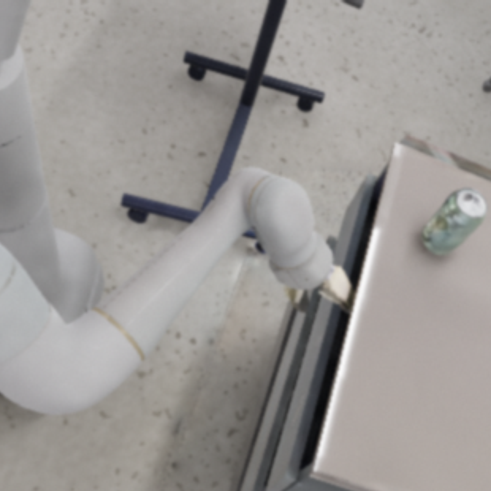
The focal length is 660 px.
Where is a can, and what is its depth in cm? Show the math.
Location: (452, 232)
Endpoints: (426, 248), (481, 193)
Apparent size = √((481 - 426)² + (248 - 193)²) = 78 px
Real size ≈ 12.8 cm
Depth = focal length · real size / apparent size = 660 · 12.8 / 78 = 108.3 cm
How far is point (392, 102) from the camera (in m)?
2.46
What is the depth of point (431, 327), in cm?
104.8
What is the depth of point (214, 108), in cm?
220.5
